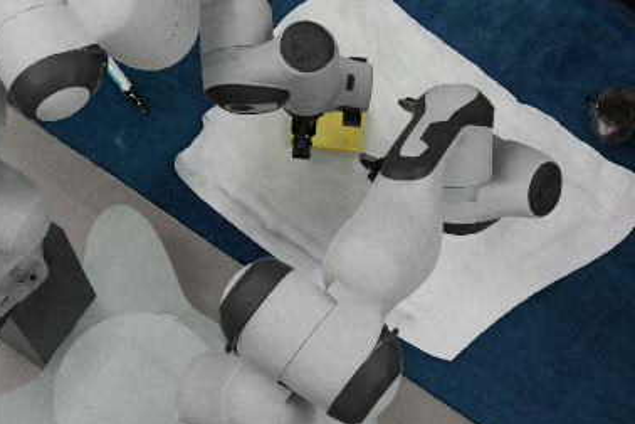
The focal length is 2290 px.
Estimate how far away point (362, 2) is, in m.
3.296
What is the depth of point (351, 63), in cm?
303.8
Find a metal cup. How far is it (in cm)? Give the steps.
Position in the image: (603, 127)
Edges: (609, 87), (609, 144)
Span in pixels = 144 - 87 = 57 px
Actual span ≈ 8.0 cm
Depth = focal length * actual span / span in pixels = 2290 * 8.0 / 57 = 321.4 cm
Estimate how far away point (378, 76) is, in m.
3.273
